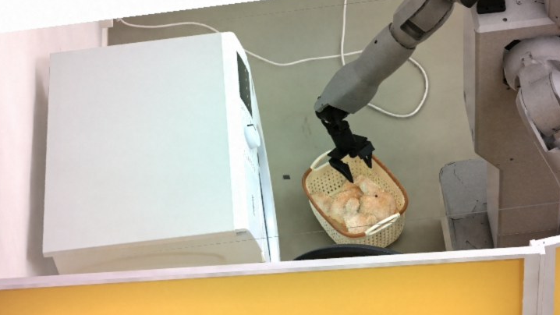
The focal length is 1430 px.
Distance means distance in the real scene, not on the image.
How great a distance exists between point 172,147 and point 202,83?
0.655 feet

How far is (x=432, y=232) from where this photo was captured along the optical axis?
13.351 ft

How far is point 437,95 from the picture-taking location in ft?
14.398

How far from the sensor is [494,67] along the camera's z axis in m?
3.111

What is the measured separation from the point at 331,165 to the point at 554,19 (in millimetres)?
1116

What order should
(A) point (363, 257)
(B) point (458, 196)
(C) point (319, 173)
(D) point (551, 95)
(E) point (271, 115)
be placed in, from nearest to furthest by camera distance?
(A) point (363, 257), (D) point (551, 95), (B) point (458, 196), (C) point (319, 173), (E) point (271, 115)

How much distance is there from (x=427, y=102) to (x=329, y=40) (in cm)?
41.4

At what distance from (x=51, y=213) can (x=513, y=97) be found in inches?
41.75

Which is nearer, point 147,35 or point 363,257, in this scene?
point 363,257

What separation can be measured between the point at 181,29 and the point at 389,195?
1.067 metres

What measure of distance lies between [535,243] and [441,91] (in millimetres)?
2094

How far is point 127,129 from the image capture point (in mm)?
3296

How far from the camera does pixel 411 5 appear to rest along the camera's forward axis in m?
3.660

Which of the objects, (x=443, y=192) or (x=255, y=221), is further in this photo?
(x=443, y=192)

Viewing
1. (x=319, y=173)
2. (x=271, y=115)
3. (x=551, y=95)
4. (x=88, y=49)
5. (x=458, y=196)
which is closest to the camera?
(x=551, y=95)

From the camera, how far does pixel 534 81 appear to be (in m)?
3.010

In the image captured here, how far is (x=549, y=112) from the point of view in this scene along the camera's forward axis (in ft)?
9.753

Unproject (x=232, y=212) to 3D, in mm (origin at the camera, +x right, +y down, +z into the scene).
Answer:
(-103, 120, 3117)

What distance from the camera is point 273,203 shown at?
389.0 centimetres

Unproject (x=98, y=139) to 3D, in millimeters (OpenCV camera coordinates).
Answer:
(-417, -40, 3285)

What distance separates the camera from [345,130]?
3.921m

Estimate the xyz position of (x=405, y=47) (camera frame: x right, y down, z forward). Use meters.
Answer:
(0.329, -0.288, 3.736)

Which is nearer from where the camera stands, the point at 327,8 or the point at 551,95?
the point at 551,95
